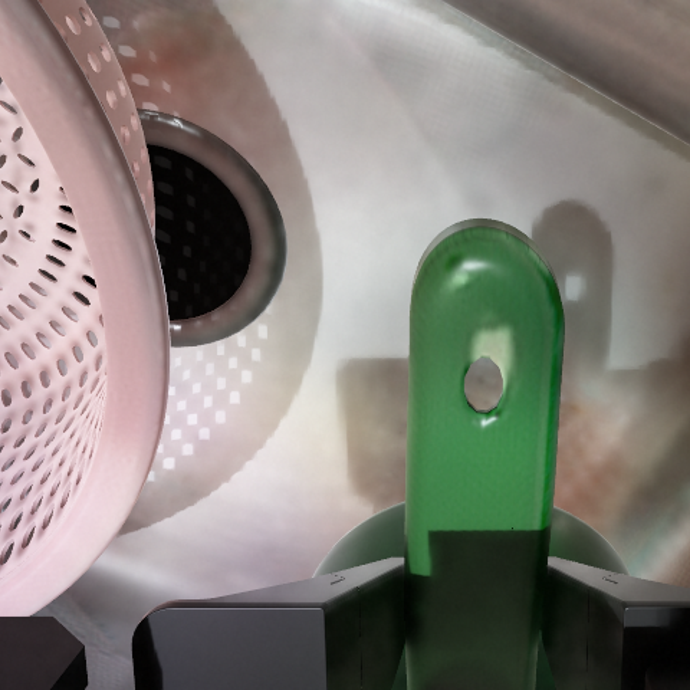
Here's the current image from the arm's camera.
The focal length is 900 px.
Which horizontal and vertical shift centers the end effector on the pink plastic colander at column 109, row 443? [mm] Digits only. Use signs: + is right and up.
Answer: (-96, 21)
how far is the pink plastic colander in front of gripper along the direction its pointing
[mm] Digits only.
Answer: 31
